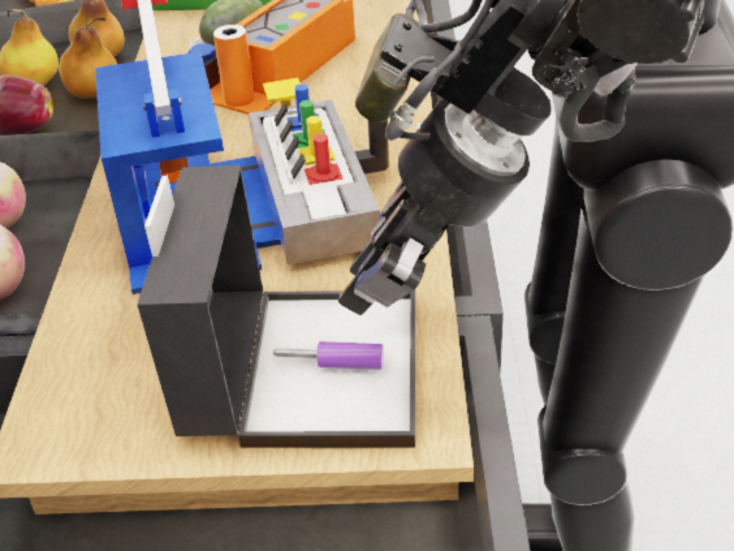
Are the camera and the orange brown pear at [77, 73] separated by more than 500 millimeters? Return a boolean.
true
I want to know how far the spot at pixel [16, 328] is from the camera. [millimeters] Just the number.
877
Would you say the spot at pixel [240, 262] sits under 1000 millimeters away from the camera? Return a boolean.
true
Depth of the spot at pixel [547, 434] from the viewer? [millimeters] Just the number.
1162
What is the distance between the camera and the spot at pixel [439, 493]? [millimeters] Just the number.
791
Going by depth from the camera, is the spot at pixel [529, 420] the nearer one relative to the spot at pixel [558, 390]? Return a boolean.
false
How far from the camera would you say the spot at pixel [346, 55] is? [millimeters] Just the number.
1200
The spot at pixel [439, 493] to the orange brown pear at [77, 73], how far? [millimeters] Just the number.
798
